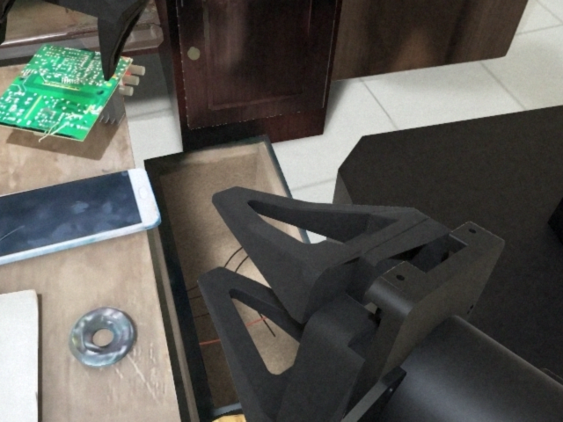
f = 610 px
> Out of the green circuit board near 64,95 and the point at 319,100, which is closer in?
The green circuit board near 64,95
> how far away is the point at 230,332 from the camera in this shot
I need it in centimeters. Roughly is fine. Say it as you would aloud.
Twenty-four centimetres
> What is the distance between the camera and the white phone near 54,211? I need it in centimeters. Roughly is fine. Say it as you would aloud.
Fifty-one centimetres
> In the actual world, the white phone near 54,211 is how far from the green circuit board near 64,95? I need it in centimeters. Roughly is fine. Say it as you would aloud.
Twelve centimetres
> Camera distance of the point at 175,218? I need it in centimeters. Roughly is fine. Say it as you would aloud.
One hundred five centimetres
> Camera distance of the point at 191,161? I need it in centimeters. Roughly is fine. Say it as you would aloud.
Ninety-seven centimetres
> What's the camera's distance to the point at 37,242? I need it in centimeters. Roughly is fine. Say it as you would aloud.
Forty-nine centimetres
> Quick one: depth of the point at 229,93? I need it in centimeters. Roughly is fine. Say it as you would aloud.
One hundred sixteen centimetres
